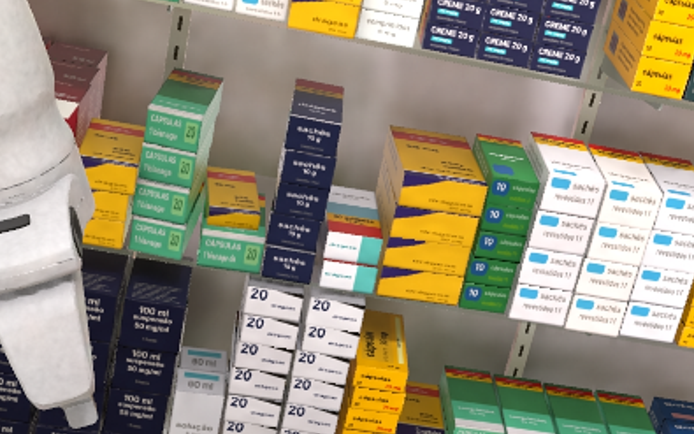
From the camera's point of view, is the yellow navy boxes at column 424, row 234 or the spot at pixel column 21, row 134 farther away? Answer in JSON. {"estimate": "yellow navy boxes at column 424, row 234"}
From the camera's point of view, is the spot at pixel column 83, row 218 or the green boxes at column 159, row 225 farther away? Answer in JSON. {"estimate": "green boxes at column 159, row 225"}
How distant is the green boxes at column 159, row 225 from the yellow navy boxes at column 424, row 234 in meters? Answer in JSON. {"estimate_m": 0.25}
